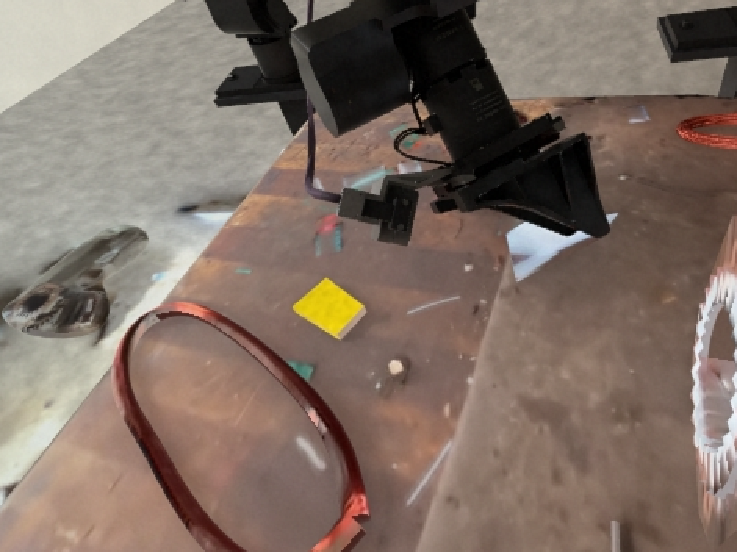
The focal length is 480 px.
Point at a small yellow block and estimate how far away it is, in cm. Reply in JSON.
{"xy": [329, 307], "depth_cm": 39.4}
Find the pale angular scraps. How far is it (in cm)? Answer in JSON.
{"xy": [526, 254], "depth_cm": 39.8}
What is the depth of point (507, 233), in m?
0.416
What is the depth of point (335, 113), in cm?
31.1
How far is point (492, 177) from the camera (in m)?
0.316
